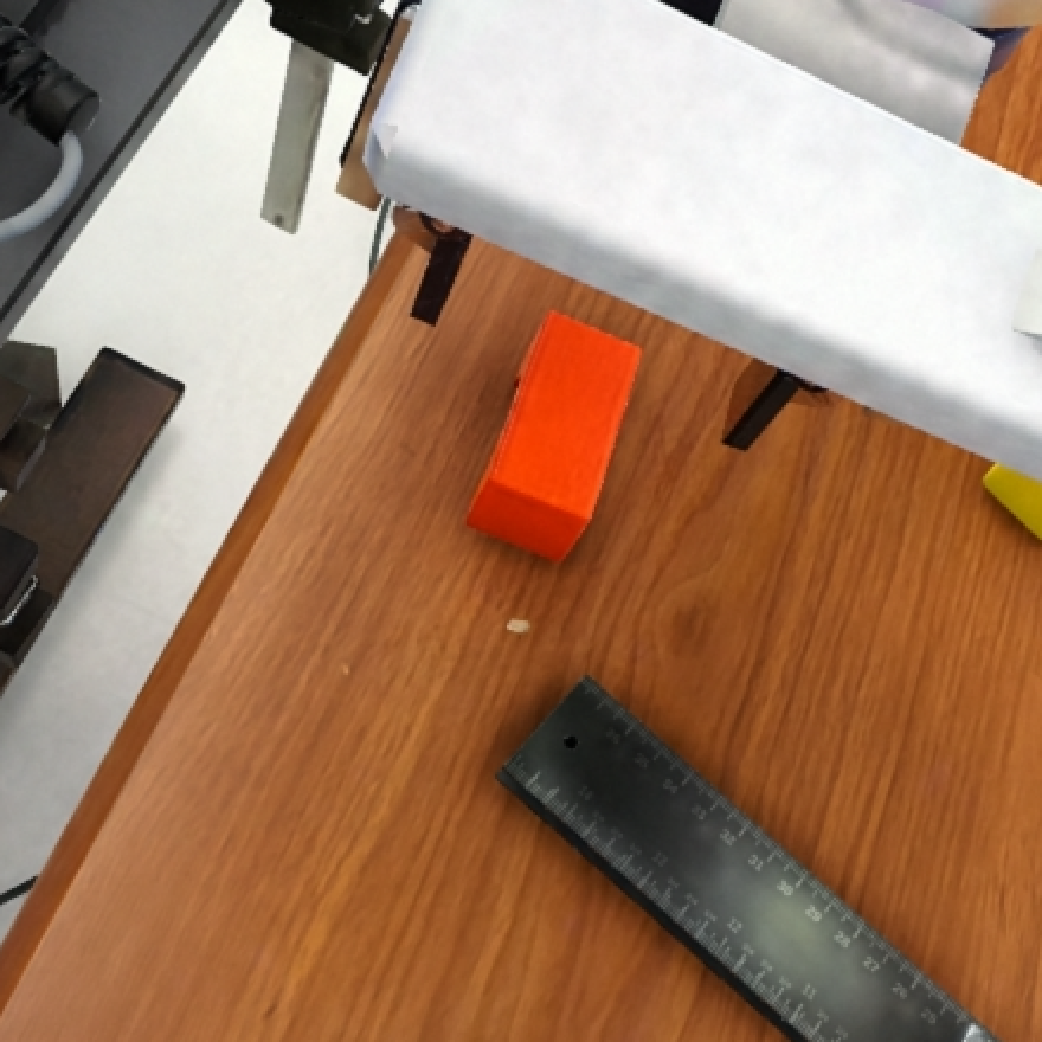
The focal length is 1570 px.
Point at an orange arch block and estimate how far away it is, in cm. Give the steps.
Position in the image: (593, 372)
Edge pixels: (518, 546), (596, 329)
Span in pixels = √((596 - 518)² + (546 - 329)²) = 231 px
True span ≈ 6.5 cm
Depth = focal length · true span / span in pixels = 1570 · 6.5 / 231 = 44.2 cm
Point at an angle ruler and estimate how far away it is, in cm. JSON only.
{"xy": [825, 1002], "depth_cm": 39.9}
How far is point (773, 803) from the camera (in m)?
0.43
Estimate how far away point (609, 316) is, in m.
0.48
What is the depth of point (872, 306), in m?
0.22
